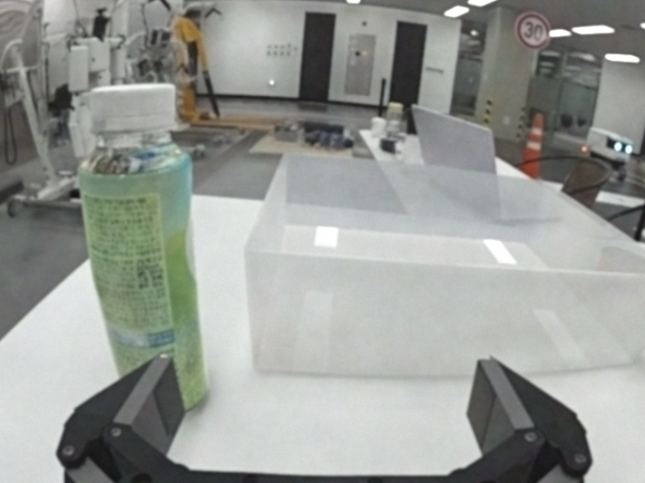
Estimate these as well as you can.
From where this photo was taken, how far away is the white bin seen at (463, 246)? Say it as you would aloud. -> Four hundred seventy-five millimetres.
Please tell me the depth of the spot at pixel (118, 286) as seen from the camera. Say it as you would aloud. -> One hundred seventy-one millimetres.
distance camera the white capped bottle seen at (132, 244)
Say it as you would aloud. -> One hundred sixty-four millimetres.
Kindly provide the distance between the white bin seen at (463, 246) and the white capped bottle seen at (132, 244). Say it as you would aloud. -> Four hundred one millimetres.
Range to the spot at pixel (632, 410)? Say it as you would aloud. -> Two hundred twenty-five millimetres.
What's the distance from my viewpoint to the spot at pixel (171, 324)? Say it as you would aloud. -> One hundred eighty-nine millimetres.
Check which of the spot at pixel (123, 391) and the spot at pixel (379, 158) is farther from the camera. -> The spot at pixel (379, 158).
